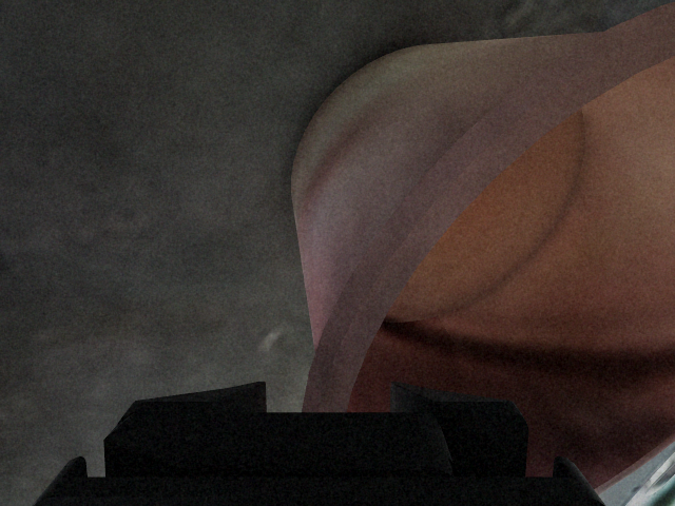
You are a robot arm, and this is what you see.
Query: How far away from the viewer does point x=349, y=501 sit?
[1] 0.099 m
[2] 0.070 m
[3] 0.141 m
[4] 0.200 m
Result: 1
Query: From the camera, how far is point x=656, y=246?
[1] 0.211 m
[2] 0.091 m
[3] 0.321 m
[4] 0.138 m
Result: 3
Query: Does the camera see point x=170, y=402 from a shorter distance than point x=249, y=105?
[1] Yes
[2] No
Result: 1
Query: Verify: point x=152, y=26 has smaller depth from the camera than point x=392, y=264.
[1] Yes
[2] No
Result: 2
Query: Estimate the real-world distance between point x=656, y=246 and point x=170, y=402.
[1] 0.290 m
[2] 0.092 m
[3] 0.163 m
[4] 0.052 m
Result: 1
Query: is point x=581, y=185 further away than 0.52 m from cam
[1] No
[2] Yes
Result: 1
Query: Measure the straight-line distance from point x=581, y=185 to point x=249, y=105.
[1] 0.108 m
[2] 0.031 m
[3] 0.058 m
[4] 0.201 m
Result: 4
